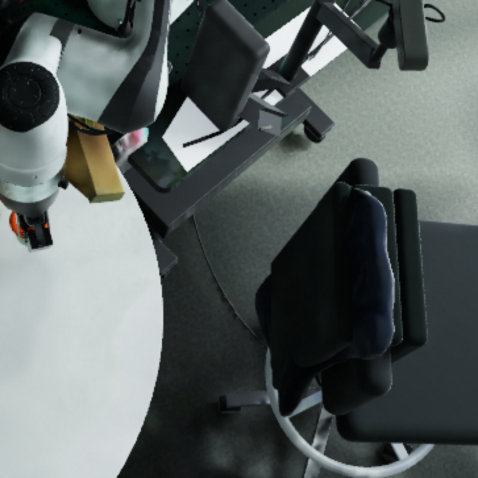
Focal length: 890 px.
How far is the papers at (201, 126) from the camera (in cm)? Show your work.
True size ≈ 10.1 cm
Endpoints: (183, 102), (217, 147)
Size in pixels = √((217 - 183)² + (147 - 102)²) = 56 px
Distance = focal length · true size / size in pixels = 890 · 10.1 / 56 = 160.5 cm
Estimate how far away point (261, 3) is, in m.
1.67
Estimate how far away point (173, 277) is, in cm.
253.4
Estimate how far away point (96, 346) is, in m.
1.32
